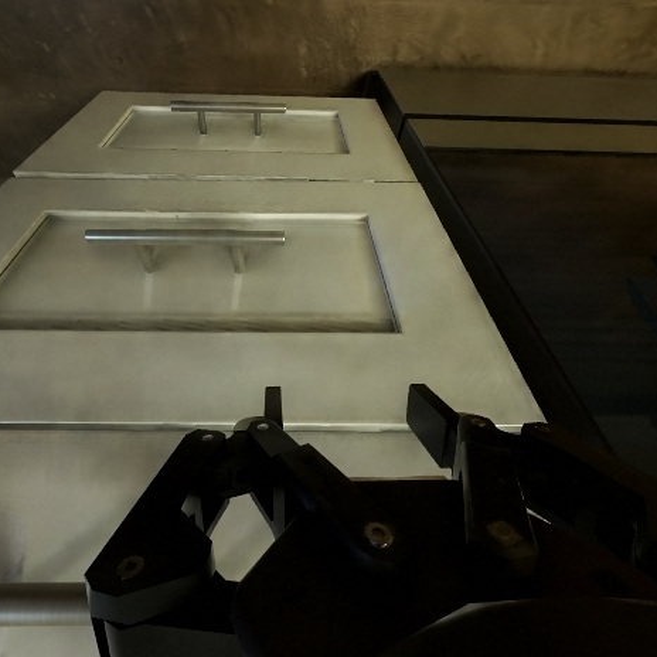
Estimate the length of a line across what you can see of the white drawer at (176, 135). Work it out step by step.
Real span: about 44.7 cm
Edges: (55, 134), (394, 138)
Span in the image = sqrt((394 - 55)^2 + (138 - 134)^2) = 339 px
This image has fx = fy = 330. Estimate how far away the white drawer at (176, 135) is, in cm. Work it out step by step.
Distance = focal length * real span / span in the image = 330 * 44.7 / 339 = 43.5 cm
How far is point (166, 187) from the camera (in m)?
0.354
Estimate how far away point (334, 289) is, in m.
0.273
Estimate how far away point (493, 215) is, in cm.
30.2
